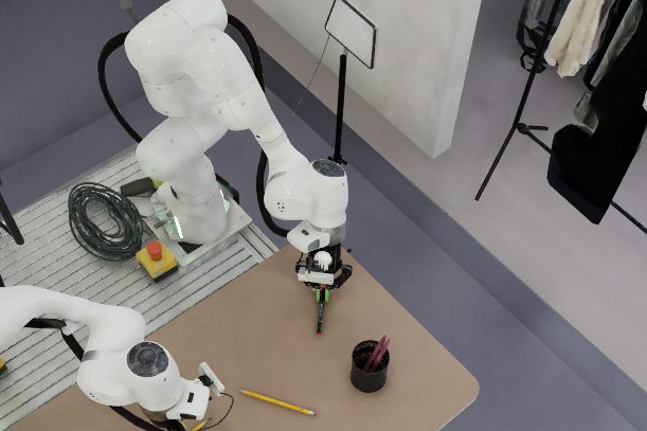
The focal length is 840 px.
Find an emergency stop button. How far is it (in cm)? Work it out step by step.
Location: (156, 259)
Opposite edges: (145, 273), (170, 252)
Size in the image = √((170 - 145)² + (273 - 252)²) = 33 px
Physical size ≈ 8.5 cm
Depth = focal length × physical size / size in the image = 840 × 8.5 / 33 = 216.4 cm
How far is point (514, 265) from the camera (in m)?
3.181
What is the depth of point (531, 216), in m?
3.303
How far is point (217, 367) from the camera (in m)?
1.901
